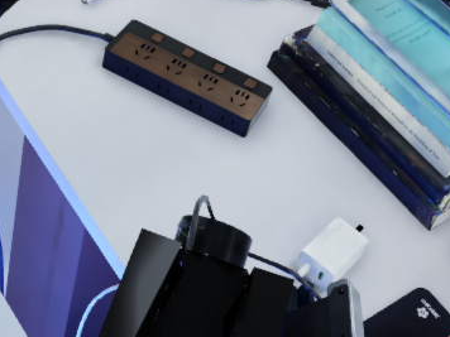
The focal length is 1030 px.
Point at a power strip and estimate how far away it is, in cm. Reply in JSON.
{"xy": [185, 70], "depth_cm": 119.4}
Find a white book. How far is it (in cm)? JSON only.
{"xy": [435, 155], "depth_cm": 116.0}
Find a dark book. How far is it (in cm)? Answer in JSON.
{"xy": [316, 100], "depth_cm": 123.0}
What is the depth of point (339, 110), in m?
1.218
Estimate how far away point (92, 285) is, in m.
1.541
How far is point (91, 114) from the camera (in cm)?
114.6
